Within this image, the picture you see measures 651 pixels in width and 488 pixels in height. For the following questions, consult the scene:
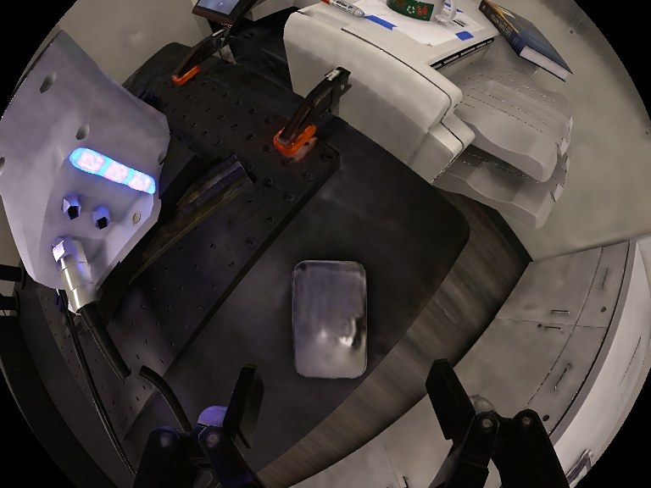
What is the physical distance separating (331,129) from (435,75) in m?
0.203

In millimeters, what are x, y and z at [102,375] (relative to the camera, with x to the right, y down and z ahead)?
(-276, 163, 171)

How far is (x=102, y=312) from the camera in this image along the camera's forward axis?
149mm

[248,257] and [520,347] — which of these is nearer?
[248,257]

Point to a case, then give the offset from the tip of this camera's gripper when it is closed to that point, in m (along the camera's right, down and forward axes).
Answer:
(338, 317), offset (-0.001, -0.005, 0.062)

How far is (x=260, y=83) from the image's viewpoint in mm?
244

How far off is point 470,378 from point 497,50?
124.9 cm

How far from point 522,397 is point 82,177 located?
111.5 centimetres

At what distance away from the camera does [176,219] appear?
0.175 m

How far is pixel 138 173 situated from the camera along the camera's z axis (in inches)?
5.19

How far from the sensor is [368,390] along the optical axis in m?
1.085

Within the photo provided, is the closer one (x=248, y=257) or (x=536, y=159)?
(x=248, y=257)

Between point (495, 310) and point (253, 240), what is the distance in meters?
1.494

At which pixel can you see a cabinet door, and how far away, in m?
[543,282], 0.871 m

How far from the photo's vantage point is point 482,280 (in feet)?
3.887

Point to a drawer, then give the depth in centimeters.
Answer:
[578,337], 46.4 centimeters

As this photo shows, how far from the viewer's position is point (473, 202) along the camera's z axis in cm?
127.3

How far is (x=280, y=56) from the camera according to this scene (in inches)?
18.82

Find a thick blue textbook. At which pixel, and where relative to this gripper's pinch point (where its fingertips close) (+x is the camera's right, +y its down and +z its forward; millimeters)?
(520, 54), offset (427, -488, 171)

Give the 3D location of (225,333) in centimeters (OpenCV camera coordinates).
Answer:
(-9.2, 8.2, 19.6)

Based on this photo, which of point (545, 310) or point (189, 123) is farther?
point (545, 310)
